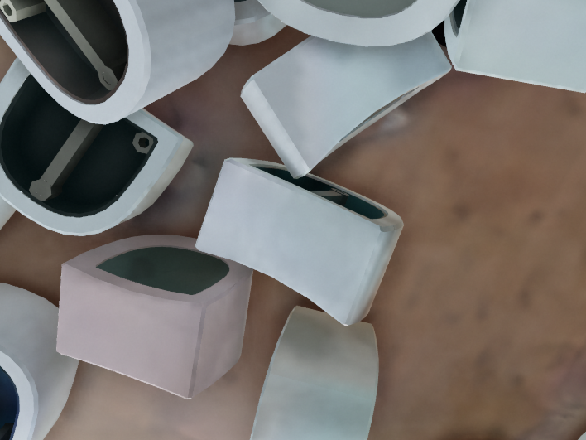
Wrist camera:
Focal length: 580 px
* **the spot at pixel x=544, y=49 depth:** 4.4 in.
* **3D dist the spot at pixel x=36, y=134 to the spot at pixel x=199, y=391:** 3.2 in.
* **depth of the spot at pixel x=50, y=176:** 6.0 in.
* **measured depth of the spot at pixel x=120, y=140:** 6.3 in.
